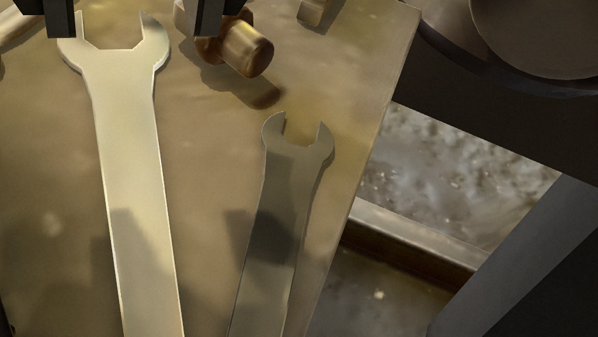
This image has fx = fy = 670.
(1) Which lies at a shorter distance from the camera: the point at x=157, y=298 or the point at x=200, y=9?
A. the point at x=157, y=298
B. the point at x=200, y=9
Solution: B
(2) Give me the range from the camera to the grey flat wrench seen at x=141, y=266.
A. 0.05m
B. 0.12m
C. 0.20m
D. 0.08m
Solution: C
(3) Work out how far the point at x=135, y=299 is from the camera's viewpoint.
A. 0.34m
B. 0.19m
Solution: B
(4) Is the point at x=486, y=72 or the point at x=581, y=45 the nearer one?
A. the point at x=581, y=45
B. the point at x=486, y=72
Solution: A
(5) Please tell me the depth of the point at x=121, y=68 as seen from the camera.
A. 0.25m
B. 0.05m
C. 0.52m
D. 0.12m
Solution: A
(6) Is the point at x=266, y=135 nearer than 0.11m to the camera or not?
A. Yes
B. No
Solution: B
